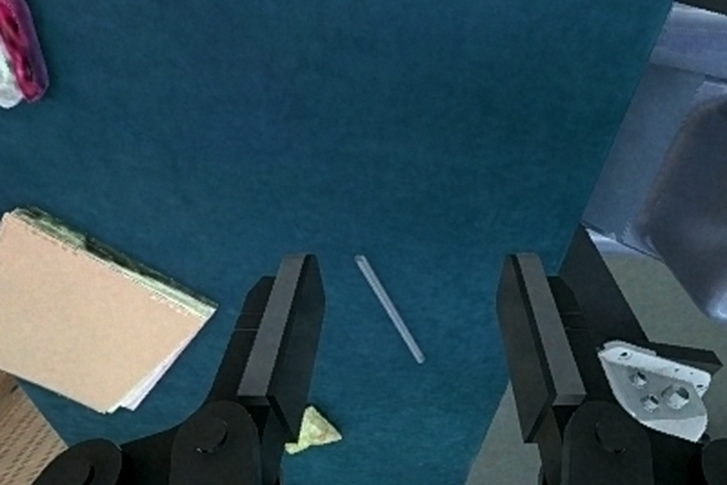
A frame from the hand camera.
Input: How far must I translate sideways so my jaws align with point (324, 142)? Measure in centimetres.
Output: Roughly 7.6 cm to the left for point (324, 142).
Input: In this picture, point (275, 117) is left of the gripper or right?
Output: Going by the photo, left.
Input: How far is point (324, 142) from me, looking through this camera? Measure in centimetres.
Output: 36.5 cm or so.
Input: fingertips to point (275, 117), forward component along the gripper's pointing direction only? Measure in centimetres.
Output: Around 26.3 cm forward.
